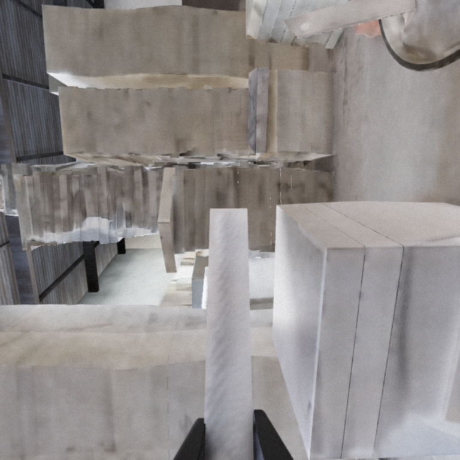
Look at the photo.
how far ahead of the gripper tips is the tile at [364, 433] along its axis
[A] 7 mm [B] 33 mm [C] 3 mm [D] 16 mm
B
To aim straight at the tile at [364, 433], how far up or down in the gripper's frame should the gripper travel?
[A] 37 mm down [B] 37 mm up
A
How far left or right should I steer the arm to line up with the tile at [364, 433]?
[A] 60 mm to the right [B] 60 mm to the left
A
